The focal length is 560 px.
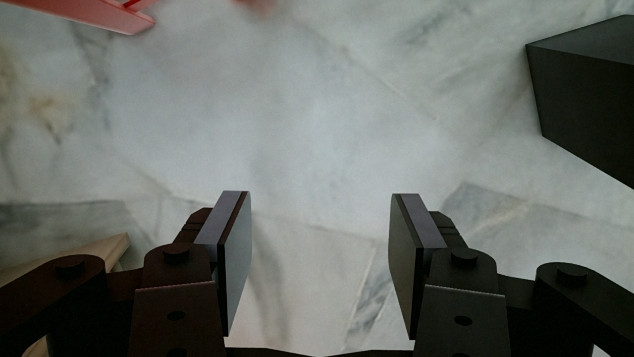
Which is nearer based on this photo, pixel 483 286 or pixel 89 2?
pixel 483 286

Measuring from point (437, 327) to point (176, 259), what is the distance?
2.04 inches

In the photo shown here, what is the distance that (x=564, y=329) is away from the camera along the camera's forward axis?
0.321ft

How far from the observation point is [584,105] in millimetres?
651

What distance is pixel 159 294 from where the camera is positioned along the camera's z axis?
0.272 feet

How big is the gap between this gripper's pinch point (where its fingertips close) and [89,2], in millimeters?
497

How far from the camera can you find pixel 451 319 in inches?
3.06

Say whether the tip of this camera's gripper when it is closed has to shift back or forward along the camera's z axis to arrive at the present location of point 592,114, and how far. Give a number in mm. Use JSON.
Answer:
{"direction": "forward", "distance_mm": 489}

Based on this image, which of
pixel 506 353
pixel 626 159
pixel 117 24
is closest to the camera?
pixel 506 353

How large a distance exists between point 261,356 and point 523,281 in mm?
57

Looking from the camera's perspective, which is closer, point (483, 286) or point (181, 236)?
point (483, 286)

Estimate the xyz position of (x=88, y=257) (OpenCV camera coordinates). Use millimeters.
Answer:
(-43, 15, 106)

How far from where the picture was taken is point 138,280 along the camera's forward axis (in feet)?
0.353

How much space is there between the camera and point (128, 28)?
2.410 ft

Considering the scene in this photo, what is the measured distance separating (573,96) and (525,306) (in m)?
0.648

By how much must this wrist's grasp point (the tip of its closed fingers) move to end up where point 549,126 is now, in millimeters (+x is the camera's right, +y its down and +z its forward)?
(329, -89, 641)

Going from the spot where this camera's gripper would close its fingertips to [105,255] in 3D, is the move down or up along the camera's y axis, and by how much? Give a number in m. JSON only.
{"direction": "down", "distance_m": 0.097}

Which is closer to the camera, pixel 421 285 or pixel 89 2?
pixel 421 285

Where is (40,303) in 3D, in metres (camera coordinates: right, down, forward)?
(-0.045, 0.020, 0.090)

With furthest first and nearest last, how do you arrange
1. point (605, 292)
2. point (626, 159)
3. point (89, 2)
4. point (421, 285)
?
point (626, 159) → point (89, 2) → point (421, 285) → point (605, 292)

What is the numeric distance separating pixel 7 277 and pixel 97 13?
0.479 meters

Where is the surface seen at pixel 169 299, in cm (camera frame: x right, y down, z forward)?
(-2.2, 1.8, 8.2)

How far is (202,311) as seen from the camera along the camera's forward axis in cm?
7.9

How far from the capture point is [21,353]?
0.278ft

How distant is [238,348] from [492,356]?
3.6 cm

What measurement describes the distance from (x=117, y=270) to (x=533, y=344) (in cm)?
86.8

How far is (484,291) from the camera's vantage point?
0.313 feet
